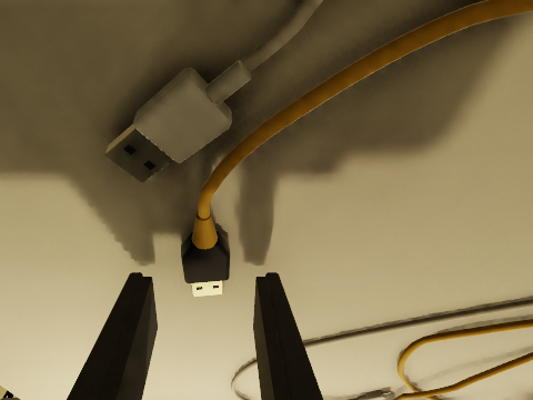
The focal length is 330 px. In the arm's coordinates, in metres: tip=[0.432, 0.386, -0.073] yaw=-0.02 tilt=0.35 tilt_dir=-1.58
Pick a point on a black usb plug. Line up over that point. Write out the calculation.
Black usb plug: pixel (210, 267)
Going straight down, the gripper lands at: (205, 279)
Gap right in the image: about 0.002 m
Gap up in the image: about 0.007 m
Image right, in the arm's axes = (cos(yaw), sin(yaw)) = (cos(-0.02), sin(-0.02)) = (1.000, -0.020)
Image up, in the arm's axes = (-sin(yaw), cos(yaw)) = (0.020, 1.000)
Move = gap right * image right + gap up * image up = 0.002 * (1.000, -0.020) + 0.007 * (0.020, 1.000) = (0.002, 0.007) m
Goal = tip + move = (0.432, 0.386) + (0.002, 0.007) = (0.434, 0.393) m
Length of the move = sqrt(0.002^2 + 0.007^2) = 0.007 m
Lined up before moving (within 0.02 m)? 0.007 < 0.02, so yes
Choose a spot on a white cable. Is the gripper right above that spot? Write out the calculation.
White cable: pixel (418, 322)
Going straight down, the gripper lands at: (205, 279)
Gap right in the image: about 0.099 m
Gap up in the image: about -0.049 m
Image right, in the arm's axes = (cos(yaw), sin(yaw)) = (cos(-0.02), sin(-0.02)) = (1.000, -0.020)
Image up, in the arm's axes = (-sin(yaw), cos(yaw)) = (0.020, 1.000)
Move = gap right * image right + gap up * image up = 0.099 * (1.000, -0.020) + (-0.049) * (0.020, 1.000) = (0.098, -0.051) m
Goal = tip + move = (0.432, 0.386) + (0.098, -0.051) = (0.530, 0.335) m
Length of the move = sqrt(0.098^2 + (-0.051)^2) = 0.110 m
Lined up (within 0.02 m)? 0.110 >= 0.02, so no
